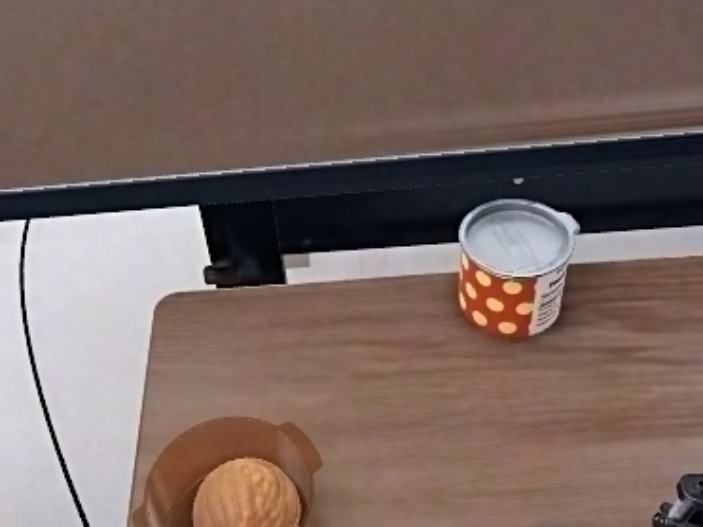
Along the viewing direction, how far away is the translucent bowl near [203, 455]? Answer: roughly 17.7 inches
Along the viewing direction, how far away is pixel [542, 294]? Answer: roughly 19.6 inches
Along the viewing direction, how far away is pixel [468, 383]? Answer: roughly 19.7 inches
